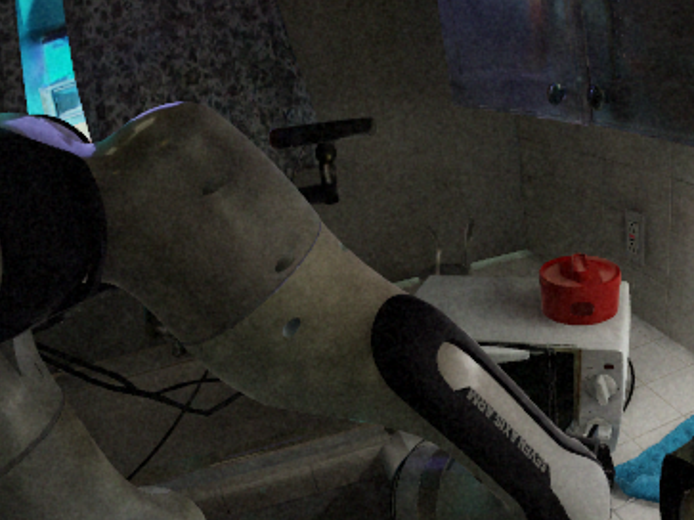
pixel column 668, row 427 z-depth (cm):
76
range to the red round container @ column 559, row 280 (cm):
75
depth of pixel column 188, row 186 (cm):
26
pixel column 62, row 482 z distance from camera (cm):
29
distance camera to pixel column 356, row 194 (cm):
141
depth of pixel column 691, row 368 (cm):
88
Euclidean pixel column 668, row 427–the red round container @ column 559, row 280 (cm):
31
